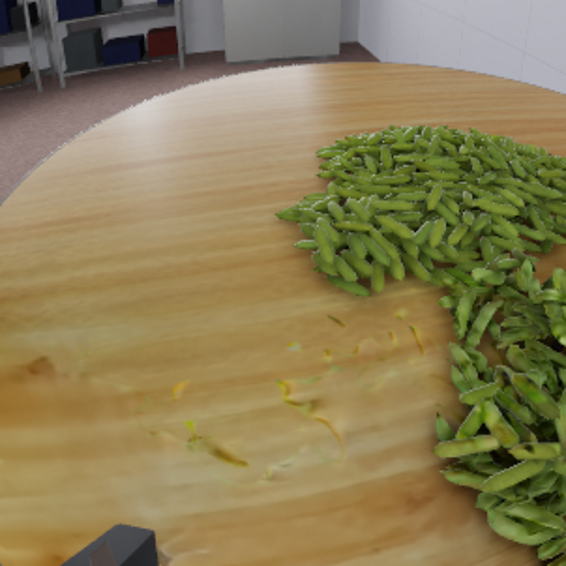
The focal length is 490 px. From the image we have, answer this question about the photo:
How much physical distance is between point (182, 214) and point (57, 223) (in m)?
0.165

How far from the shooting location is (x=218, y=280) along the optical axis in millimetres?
479

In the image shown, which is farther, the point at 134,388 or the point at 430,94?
the point at 430,94

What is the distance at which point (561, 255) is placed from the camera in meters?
0.472

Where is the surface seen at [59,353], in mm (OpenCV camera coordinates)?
(-202, 65, 414)

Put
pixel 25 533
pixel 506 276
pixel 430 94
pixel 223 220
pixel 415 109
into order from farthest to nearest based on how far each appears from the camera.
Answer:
1. pixel 430 94
2. pixel 415 109
3. pixel 223 220
4. pixel 506 276
5. pixel 25 533

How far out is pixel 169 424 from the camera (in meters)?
0.357

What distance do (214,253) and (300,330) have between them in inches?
5.60

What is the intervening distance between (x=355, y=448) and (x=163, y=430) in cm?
14.0

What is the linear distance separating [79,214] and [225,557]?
45.4cm

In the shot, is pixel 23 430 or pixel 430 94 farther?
pixel 430 94

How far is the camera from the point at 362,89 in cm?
88.5

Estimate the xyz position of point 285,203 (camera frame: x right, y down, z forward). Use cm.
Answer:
(0.3, -9.4, 57.8)

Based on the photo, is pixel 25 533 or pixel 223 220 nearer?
pixel 25 533

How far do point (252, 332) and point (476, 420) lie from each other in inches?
7.87

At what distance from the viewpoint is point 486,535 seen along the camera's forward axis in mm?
269

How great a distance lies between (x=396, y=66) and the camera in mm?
1004

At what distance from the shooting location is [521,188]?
0.517 meters

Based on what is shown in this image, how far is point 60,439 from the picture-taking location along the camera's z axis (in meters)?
0.346

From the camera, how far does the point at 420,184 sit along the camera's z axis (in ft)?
1.779

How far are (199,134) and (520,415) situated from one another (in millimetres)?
628

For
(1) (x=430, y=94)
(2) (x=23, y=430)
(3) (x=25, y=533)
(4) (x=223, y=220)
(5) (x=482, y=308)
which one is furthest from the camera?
(1) (x=430, y=94)

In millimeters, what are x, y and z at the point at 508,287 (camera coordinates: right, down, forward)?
(210, 7, 428)
